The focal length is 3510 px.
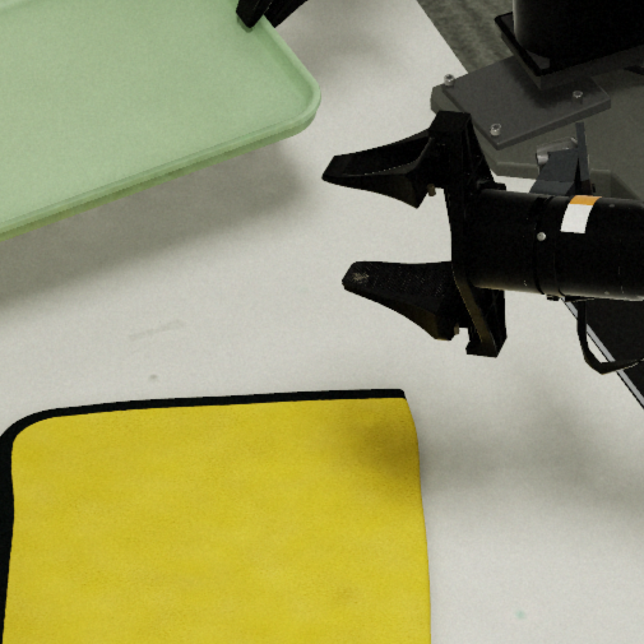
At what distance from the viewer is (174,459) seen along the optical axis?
7.741 feet

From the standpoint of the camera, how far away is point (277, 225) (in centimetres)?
255.6

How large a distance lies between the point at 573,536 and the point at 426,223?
0.34 meters

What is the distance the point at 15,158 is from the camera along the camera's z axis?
7.894 feet

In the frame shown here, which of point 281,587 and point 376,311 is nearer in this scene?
point 281,587

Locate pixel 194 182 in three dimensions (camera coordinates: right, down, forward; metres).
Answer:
(-0.094, -0.103, 2.596)

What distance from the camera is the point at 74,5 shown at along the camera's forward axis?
253.2cm

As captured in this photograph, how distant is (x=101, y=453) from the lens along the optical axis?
2366 millimetres

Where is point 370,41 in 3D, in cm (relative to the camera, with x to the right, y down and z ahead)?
(3.8, -21.8, 272.3)

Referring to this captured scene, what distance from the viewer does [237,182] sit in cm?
259.4

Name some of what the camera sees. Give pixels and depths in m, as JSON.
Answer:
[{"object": "yellow towel", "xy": [96, 597], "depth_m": 2.263}, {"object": "green tray", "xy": [158, 61], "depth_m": 2.473}]

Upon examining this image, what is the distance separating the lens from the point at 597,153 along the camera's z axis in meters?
2.58

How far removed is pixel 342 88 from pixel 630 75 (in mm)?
219

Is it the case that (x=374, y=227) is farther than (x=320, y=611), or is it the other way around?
(x=374, y=227)

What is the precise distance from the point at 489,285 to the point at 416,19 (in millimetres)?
765

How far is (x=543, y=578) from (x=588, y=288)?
13.62 inches

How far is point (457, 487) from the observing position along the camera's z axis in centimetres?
234.1

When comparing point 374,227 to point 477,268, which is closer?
point 477,268
